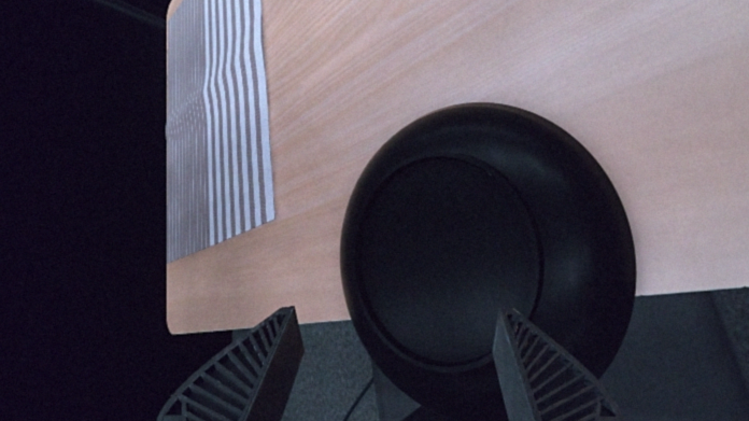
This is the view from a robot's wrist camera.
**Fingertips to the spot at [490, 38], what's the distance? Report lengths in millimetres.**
182

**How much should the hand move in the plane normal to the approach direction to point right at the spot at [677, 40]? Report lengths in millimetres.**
130 to the right, 99 up

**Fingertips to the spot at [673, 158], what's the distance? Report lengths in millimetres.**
143

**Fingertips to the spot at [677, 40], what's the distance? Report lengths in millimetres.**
181

